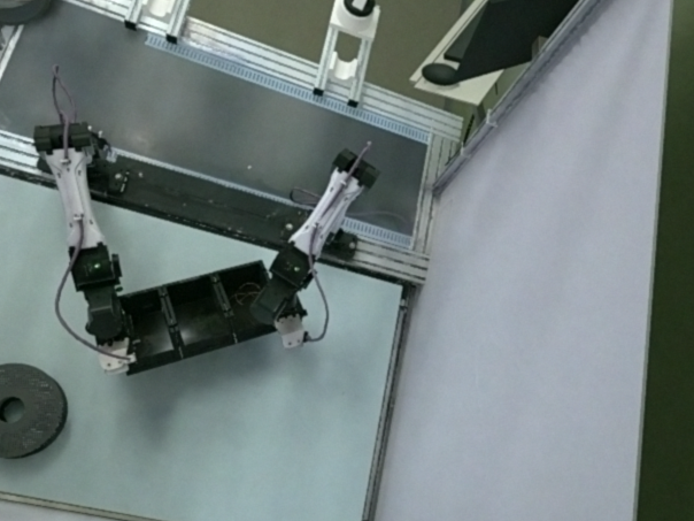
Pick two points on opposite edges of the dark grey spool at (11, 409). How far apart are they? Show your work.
Physical size ≈ 20.3 cm
Edge pixels: (11, 363), (11, 458)
Size in the image = 458 - 363 = 95 px
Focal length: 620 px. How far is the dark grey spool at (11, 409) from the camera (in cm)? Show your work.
Distance from the camera = focal length × physical size / size in the image = 620 × 20.3 / 95 = 132.5 cm
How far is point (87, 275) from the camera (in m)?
1.14
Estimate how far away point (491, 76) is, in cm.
147.6
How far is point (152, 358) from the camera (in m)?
1.35
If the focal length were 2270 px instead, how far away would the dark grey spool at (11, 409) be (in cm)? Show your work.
Distance from the camera = focal length × physical size / size in the image = 2270 × 20.3 / 95 = 485.1 cm
